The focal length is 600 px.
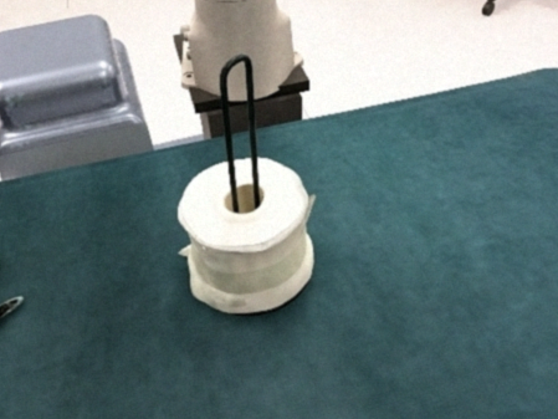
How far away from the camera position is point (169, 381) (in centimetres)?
55.4

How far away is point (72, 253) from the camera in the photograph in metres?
0.67

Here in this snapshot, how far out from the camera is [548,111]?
0.81 metres

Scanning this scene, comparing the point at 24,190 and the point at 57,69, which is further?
the point at 57,69

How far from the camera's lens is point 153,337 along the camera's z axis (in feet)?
1.93

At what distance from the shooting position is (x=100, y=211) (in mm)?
718

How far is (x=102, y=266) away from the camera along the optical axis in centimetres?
65.7

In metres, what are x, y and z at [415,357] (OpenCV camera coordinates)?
(0.128, 0.139, 0.560)

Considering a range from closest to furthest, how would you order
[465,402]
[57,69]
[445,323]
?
[465,402] < [445,323] < [57,69]

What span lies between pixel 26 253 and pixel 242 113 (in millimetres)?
354

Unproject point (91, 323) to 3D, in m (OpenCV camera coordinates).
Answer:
(-0.191, 0.117, 0.604)

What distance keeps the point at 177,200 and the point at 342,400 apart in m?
0.32

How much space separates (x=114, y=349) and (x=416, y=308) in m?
0.30

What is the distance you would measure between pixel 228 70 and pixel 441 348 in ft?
1.07

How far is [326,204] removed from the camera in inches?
27.87

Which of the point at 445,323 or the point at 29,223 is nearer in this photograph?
the point at 445,323

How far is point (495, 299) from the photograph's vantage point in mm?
602

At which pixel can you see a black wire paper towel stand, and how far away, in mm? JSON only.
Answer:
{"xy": [225, 70], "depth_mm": 450}
